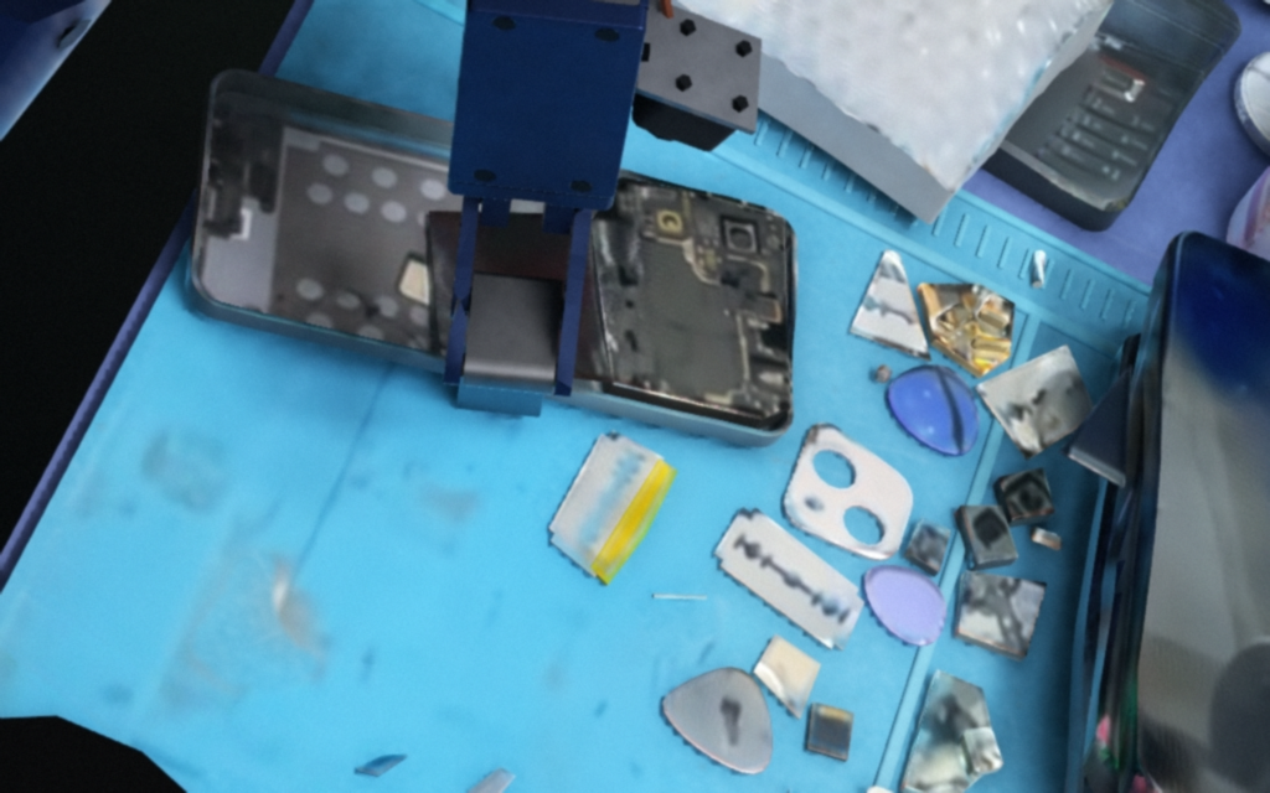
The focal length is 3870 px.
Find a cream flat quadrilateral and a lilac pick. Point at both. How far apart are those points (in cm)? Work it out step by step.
Cream flat quadrilateral: at (796, 669), depth ≈ 100.1 cm
Lilac pick: at (922, 622), depth ≈ 102.5 cm
Difference in the image plane ≈ 3.6 cm
Depth difference = 102.5 - 100.1 = 2.4 cm
Total distance = sqrt(difference in the image plane^2 + depth difference^2) = sqrt(3.6^2 + 2.4^2) = 4.3 cm
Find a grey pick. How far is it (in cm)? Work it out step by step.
Pixel: (718, 718)
Edge pixels: (689, 679), (770, 759)
Size in the image = sqrt((770 - 689)^2 + (759 - 679)^2) = 114 px
Real size ≈ 2.9 cm
Distance = focal length * real size / size in the image = 3870 * 2.9 / 114 = 98.4 cm
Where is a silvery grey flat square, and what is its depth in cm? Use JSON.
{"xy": [1052, 411], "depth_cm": 108.1}
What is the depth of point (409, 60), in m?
1.067
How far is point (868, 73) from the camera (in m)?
1.086
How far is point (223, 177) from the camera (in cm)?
101.7
